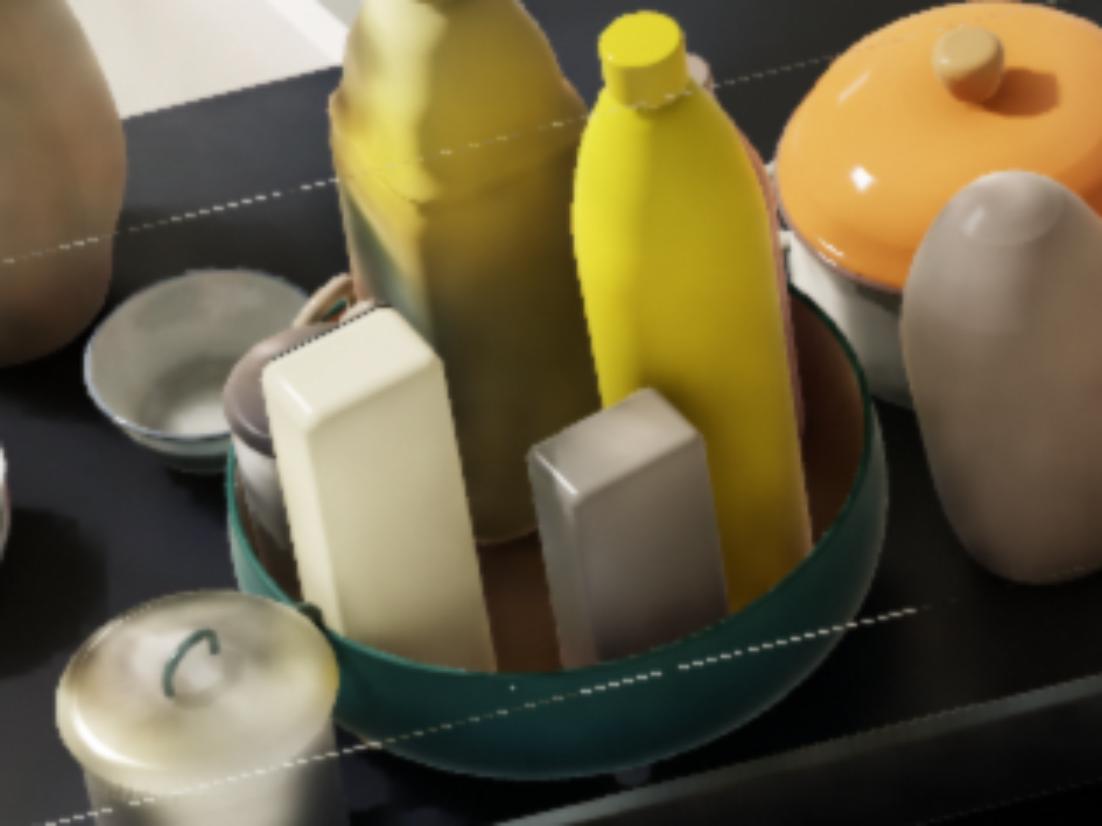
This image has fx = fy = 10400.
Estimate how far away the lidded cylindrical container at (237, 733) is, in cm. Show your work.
True span ~ 10.3 cm
Endpoints: (84, 772), (332, 710)
Apparent span = sqrt((332 - 84)**2 + (772 - 710)**2) = 256 px
Depth = focal length * true span / apparent span = 10400 * 10.3 / 256 = 418.4 cm
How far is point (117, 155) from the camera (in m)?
4.514
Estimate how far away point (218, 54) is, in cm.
489.2
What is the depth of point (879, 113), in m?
4.395
